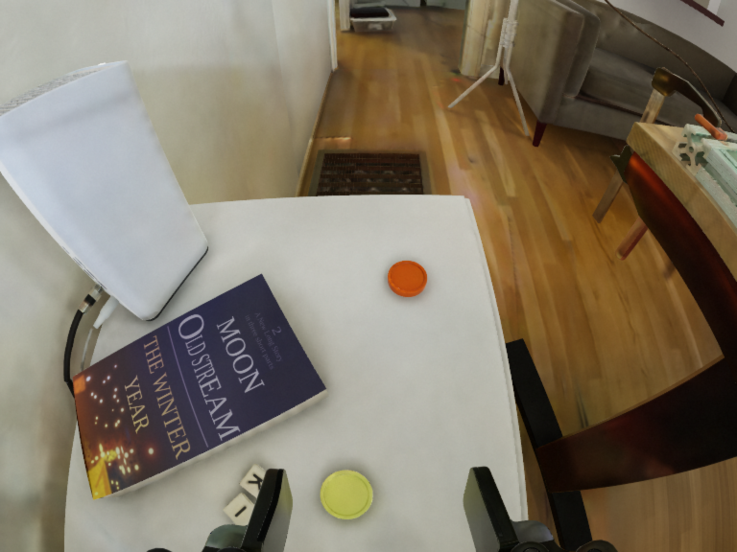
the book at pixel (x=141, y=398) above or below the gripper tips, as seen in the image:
above
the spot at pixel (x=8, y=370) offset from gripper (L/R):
12 in to the left
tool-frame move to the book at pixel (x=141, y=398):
6 in to the left, 1 in down, 3 in forward
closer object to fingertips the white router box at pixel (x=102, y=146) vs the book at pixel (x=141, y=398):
the book
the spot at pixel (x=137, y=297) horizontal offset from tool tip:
7 in to the left
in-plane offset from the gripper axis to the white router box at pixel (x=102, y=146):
7 in to the left, 6 in up
